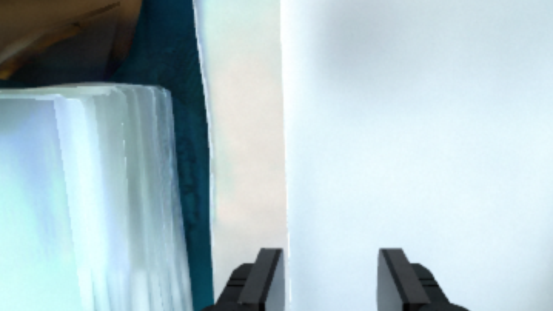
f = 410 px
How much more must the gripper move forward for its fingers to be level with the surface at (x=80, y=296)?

0.071 metres

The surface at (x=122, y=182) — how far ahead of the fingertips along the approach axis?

0.115 metres

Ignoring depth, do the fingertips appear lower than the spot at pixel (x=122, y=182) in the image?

yes

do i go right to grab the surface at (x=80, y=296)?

no

